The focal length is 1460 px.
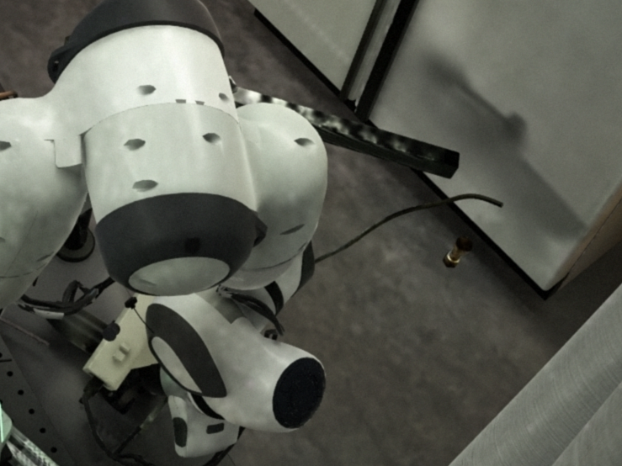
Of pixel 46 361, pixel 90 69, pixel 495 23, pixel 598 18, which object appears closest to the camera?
pixel 90 69

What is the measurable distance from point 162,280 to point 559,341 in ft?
6.236

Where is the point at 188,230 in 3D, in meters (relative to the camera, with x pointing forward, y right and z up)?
(0.931, -0.079, 0.001)

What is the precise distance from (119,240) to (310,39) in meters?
1.939

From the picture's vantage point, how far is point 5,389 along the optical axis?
1.581 m

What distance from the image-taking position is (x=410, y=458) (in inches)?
100.71

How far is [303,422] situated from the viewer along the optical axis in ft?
4.480

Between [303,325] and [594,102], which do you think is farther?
[303,325]

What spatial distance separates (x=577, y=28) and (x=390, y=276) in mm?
673

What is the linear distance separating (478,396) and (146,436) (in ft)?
3.796

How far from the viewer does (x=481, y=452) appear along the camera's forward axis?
837 mm

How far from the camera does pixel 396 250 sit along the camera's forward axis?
2.792 meters

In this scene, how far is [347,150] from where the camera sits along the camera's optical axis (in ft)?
9.505

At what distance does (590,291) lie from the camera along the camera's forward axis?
2.836m

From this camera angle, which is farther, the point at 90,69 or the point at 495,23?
the point at 495,23

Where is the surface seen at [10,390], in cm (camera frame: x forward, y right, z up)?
(158.1, -32.6, -17.1)

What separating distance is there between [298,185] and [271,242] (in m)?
0.059

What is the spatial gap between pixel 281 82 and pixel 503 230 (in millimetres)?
578

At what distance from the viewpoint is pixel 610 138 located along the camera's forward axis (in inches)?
92.97

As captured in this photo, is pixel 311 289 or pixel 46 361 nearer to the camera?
pixel 46 361

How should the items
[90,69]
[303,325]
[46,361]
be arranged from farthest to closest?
[303,325], [46,361], [90,69]

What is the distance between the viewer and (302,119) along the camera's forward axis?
1.064 metres

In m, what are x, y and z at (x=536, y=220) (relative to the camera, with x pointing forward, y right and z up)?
(2.607, 0.404, 0.022)
